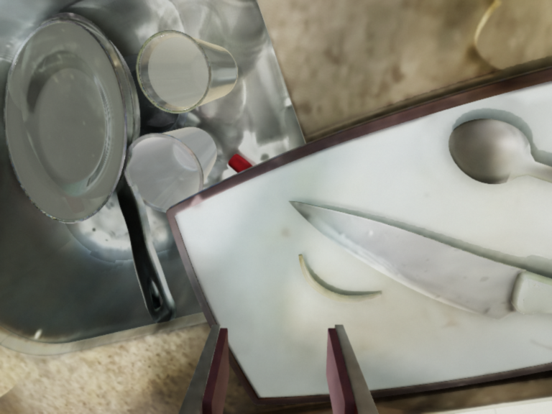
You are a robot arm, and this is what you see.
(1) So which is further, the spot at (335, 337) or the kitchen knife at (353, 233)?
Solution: The kitchen knife at (353, 233) is deeper.
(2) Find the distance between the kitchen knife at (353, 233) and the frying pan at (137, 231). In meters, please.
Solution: 0.229 m or so.
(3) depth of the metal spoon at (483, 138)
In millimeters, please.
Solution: I'd estimate 248 mm.
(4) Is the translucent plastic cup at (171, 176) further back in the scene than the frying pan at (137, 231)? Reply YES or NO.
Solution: YES
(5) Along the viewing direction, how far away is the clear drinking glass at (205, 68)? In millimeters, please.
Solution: The depth is 338 mm.
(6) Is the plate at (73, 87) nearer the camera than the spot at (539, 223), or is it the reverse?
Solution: I'd say the spot at (539, 223).
